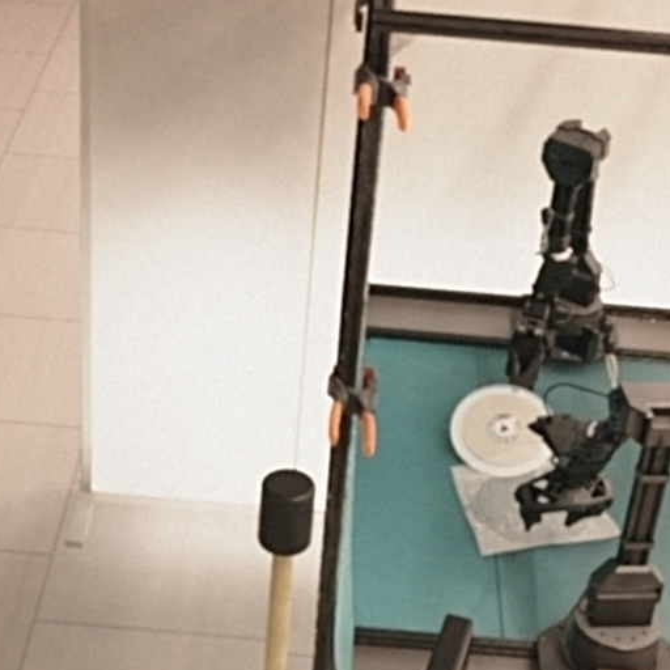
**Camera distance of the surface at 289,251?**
Around 11.8 feet

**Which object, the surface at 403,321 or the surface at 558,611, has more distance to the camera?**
The surface at 403,321

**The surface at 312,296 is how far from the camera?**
Around 12.0 feet

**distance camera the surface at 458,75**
Around 11.1 feet

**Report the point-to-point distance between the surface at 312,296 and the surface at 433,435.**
Around 2.5 feet

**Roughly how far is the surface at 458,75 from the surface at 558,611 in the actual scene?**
Around 4.0 feet

